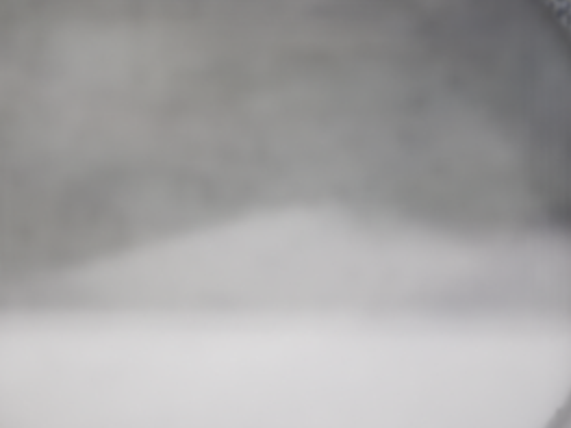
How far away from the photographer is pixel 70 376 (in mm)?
75

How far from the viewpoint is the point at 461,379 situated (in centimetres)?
7.6

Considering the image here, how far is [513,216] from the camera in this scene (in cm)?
7.4

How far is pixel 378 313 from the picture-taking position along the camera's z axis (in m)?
0.075

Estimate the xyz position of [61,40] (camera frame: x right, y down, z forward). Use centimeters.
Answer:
(-1.0, -0.8, 7.1)

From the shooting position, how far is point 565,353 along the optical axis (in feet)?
0.248

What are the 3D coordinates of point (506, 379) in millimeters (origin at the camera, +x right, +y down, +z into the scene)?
(10, 8, 76)

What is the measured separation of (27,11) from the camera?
0.071 meters

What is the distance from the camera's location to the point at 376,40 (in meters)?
0.071

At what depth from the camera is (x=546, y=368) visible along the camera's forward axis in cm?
7.6

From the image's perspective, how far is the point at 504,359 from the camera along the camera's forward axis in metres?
0.075

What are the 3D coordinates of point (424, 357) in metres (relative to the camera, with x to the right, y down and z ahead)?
(0.007, 0.007, 0.075)
